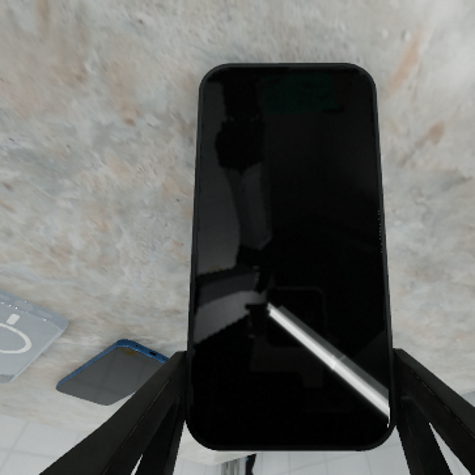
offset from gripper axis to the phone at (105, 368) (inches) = left by 7.4, then down by 6.5
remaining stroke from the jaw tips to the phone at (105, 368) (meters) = 0.125
